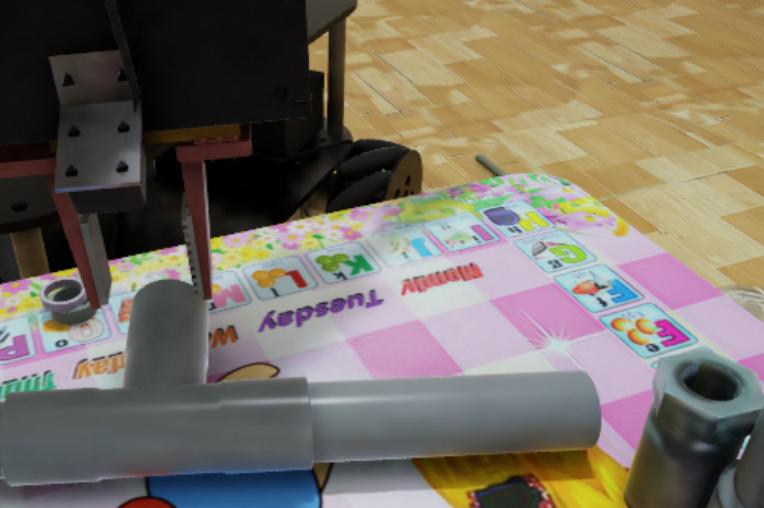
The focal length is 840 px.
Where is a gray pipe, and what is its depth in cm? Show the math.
Pixel: (420, 419)
Edge pixels: (312, 422), (600, 408)
Size in the image = √((600 - 312)² + (422 - 408)²) = 288 px
True size ≈ 11.5 cm
Distance = focal length × true size / size in the image = 840 × 11.5 / 288 = 33.5 cm
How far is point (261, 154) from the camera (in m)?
0.981
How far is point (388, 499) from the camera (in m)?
0.335
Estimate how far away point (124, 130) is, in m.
0.270
